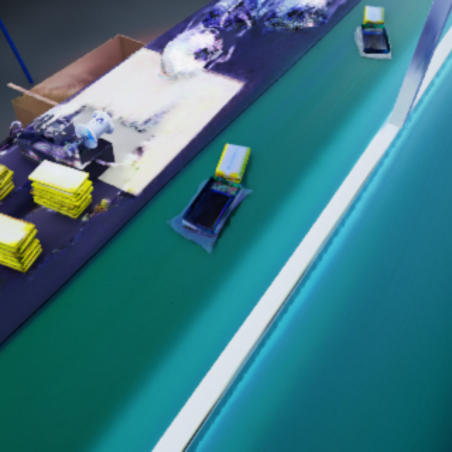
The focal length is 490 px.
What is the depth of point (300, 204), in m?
1.054
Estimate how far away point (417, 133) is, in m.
1.208
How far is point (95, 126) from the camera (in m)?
1.040
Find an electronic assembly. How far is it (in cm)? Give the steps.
Position in the image: (211, 195)
Edges: (208, 180), (237, 198)
Size in the image = sqrt((237 - 208)^2 + (198 - 180)^2) = 34 px
Real size: about 7.9 cm
Distance = focal length * real size / size in the image = 490 * 7.9 / 34 = 113.9 cm
